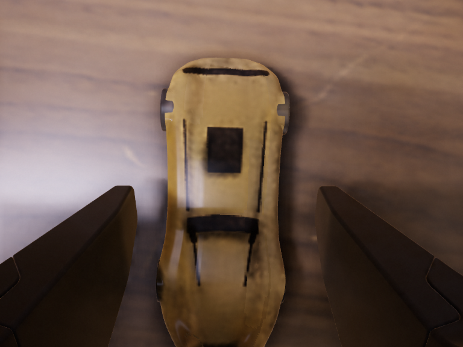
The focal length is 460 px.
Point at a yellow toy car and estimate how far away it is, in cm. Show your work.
Position in the image: (228, 199)
Endpoints: (167, 201), (277, 204)
Span in the image = √((277 − 167)² + (204 − 201)²) = 110 px
Physical span ≈ 2.7 cm
Distance from the camera = focal length × physical span / span in the image = 460 × 2.7 / 110 = 11.3 cm
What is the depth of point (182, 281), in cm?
10.8
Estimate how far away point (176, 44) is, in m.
0.12
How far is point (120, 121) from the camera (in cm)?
12.1
